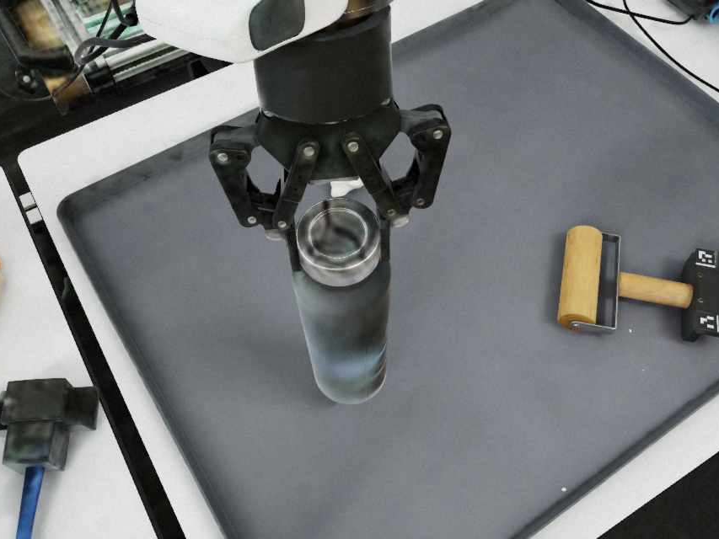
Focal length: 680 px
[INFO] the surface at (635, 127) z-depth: 905 millimeters.
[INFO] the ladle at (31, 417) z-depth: 665 millimeters.
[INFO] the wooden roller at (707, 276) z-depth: 738 millimeters.
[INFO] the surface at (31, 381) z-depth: 684 millimeters.
